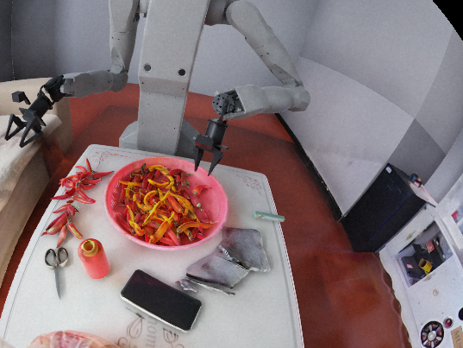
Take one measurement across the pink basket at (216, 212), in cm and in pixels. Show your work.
Physical size ≈ 35.8 cm
Edges: (104, 203), (228, 203)
Apparent size = 228 - 104 = 124 px
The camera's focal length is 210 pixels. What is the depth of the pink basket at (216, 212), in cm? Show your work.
Distance = focal length * physical size / apparent size = 210 * 35.8 / 124 = 60.6 cm
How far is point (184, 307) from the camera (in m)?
0.416
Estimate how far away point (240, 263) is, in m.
0.518
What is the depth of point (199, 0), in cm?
42.7
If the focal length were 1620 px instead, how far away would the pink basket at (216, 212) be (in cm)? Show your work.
Distance = focal length * physical size / apparent size = 1620 * 35.8 / 124 = 467.7 cm
